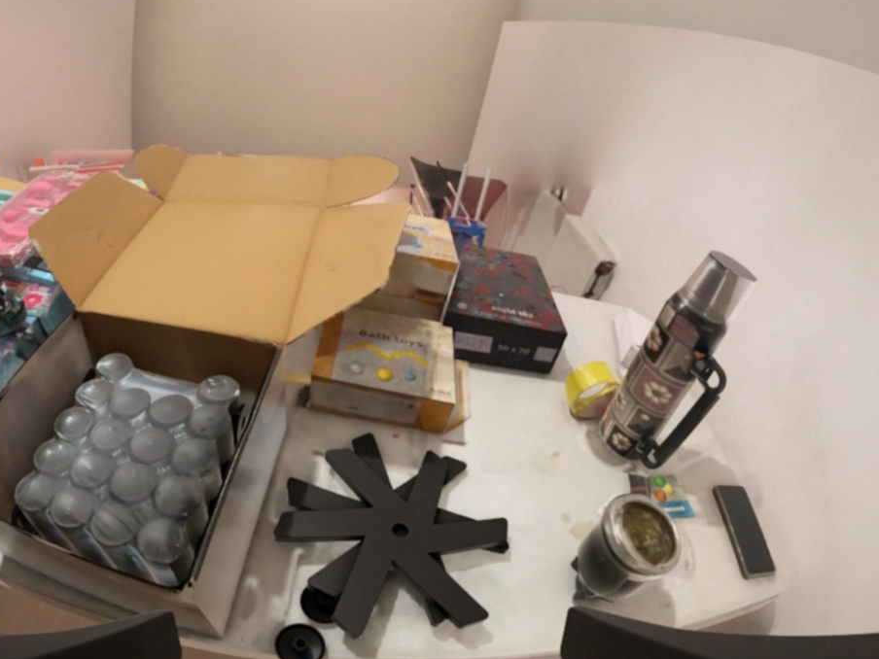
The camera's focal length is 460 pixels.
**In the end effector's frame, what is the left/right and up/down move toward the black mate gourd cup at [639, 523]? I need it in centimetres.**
27.3 centimetres right and 13.1 centimetres down

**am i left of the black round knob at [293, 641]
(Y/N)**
N

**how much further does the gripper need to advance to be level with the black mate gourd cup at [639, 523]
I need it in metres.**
roughly 0.313 metres

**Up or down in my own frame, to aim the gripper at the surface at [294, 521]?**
down

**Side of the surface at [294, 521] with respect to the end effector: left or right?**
left

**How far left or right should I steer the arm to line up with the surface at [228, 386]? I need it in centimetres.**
15.6 centimetres left

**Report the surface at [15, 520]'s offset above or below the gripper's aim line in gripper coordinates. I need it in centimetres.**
11.2 centimetres down

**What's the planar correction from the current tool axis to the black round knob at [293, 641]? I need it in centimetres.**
7.3 centimetres left and 19.9 centimetres down

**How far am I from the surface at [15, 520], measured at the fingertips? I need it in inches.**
roughly 17.0 inches

